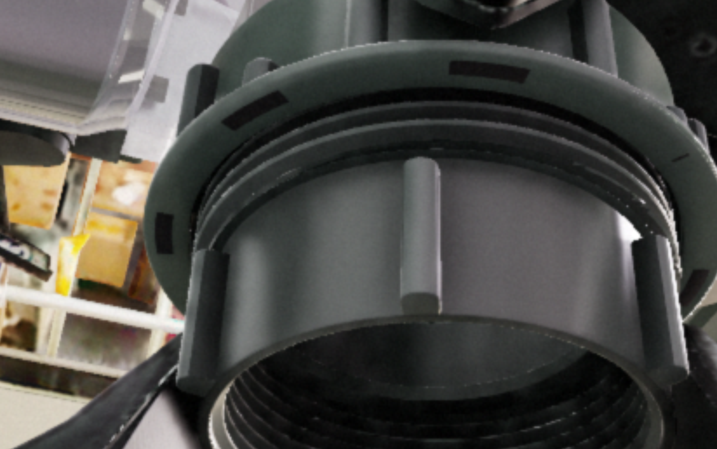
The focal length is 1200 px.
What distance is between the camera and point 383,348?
16.4cm

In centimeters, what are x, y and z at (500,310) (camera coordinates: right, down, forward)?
(1.3, 0.8, 10.9)

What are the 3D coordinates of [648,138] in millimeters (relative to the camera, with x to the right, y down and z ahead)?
(30, -9, 125)

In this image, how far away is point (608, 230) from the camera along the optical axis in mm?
122

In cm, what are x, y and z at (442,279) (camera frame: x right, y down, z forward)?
(0.8, 0.5, 11.1)

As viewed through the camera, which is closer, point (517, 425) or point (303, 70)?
point (303, 70)

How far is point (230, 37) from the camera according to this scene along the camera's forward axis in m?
0.141

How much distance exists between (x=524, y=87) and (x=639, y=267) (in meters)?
0.022

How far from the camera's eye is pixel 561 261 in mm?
115

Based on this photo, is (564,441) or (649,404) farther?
(564,441)

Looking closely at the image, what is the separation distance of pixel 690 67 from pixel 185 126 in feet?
0.418

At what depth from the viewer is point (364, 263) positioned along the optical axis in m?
0.113

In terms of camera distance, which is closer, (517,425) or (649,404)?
(649,404)

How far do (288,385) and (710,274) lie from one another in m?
0.054

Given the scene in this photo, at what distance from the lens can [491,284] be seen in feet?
0.363

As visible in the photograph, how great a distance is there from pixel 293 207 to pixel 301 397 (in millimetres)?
37

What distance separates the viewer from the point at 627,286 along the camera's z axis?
120mm

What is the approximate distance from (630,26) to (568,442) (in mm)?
50

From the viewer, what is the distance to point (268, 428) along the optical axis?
0.144 meters

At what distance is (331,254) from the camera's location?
0.115 metres
